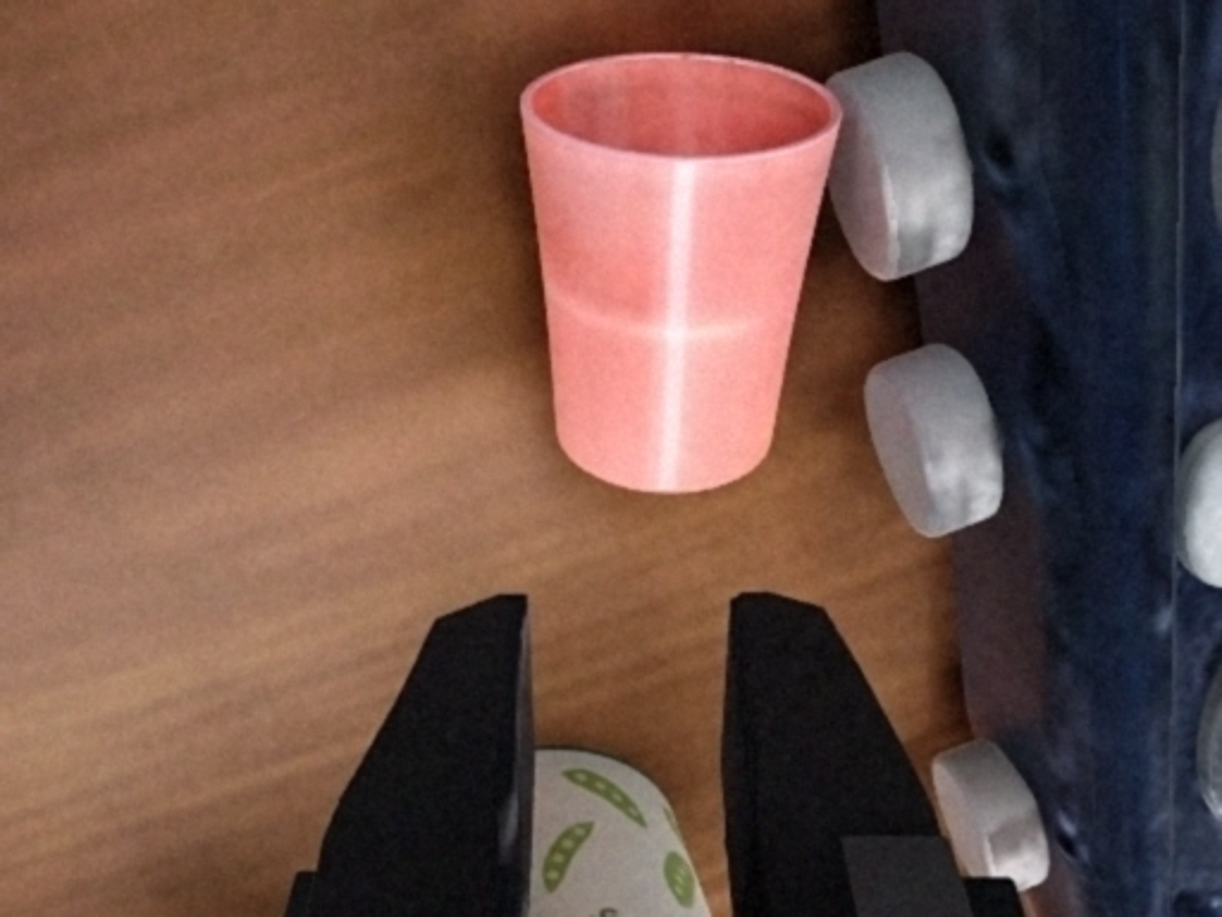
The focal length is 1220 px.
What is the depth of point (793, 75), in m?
0.167
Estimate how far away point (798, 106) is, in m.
0.169
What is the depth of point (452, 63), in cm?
16.9
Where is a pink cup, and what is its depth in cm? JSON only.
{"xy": [631, 285], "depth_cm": 15.3}
